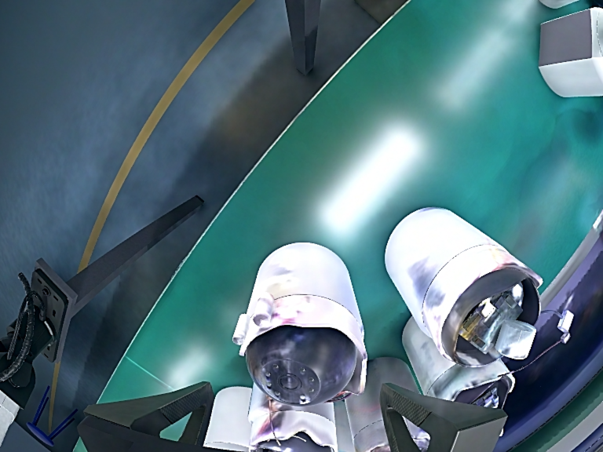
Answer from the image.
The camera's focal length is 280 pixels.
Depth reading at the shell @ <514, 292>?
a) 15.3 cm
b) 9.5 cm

a) 15.3 cm

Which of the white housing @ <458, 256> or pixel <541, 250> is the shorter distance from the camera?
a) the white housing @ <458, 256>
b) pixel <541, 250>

a) the white housing @ <458, 256>

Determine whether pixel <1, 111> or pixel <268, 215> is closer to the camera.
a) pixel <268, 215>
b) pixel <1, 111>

a) pixel <268, 215>

